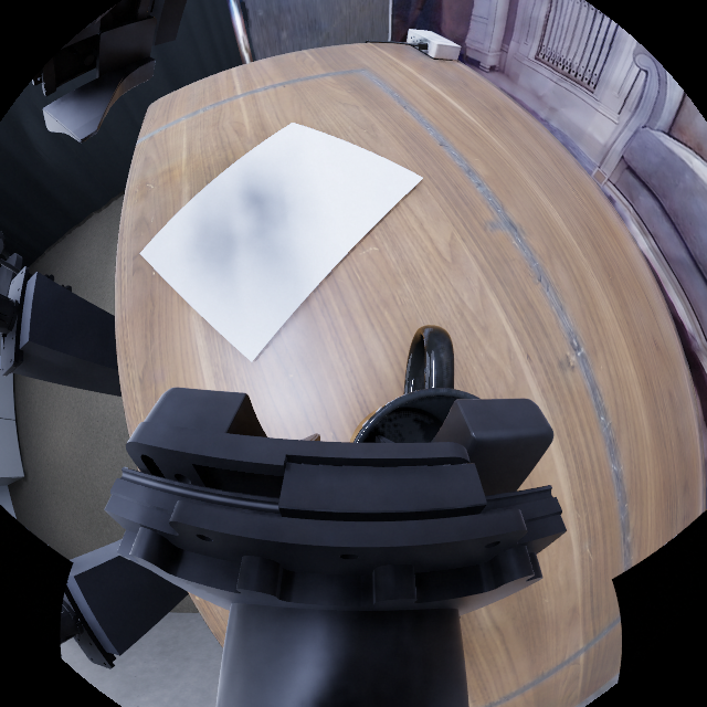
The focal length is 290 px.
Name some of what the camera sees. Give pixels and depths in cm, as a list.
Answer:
- white paper [271, 234]: 27.2 cm
- white power strip [439, 43]: 36.2 cm

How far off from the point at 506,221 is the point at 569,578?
419mm

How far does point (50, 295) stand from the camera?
1.036ft

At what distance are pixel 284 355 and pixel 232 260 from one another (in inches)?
4.55

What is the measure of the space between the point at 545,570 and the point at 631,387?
0.771ft

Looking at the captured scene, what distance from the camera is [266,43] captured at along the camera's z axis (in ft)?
2.971

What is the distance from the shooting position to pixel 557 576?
7.52 inches

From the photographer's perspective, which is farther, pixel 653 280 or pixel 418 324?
pixel 653 280

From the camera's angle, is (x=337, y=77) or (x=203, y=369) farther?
(x=337, y=77)

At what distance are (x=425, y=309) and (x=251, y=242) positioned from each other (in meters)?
0.186

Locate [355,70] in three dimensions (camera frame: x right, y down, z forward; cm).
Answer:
(0.3, -55.7, 37.9)

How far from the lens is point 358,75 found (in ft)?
1.217

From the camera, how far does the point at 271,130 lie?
322 millimetres

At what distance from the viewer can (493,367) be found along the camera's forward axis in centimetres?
24.4

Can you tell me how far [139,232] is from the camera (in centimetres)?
28.3

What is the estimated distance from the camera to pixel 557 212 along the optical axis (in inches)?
11.52

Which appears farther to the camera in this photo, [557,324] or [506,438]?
[557,324]

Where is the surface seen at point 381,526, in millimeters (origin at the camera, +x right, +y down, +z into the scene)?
(3, 21, 31)
